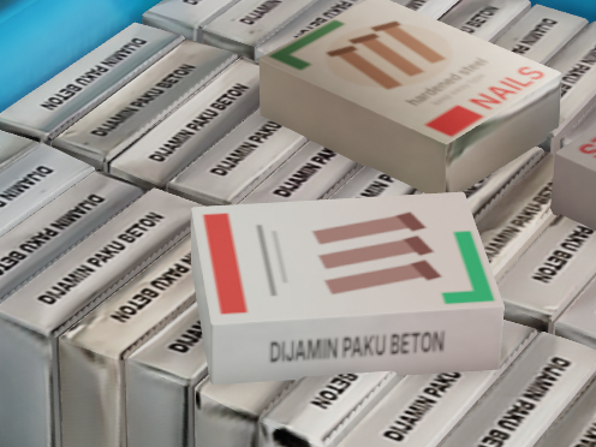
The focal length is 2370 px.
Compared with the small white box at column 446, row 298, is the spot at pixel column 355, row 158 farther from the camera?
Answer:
Yep
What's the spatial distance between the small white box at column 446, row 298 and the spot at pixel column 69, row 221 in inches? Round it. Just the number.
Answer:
6
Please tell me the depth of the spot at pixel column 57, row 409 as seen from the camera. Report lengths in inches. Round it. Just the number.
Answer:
30
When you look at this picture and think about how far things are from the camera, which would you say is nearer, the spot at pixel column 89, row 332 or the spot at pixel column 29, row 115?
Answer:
spot at pixel column 89, row 332
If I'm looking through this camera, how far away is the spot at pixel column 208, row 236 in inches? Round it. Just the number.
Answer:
30
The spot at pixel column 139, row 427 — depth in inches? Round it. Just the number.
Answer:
30
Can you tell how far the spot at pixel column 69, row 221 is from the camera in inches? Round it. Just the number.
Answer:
32
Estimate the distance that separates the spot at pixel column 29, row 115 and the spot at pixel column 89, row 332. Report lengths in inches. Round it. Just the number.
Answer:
6
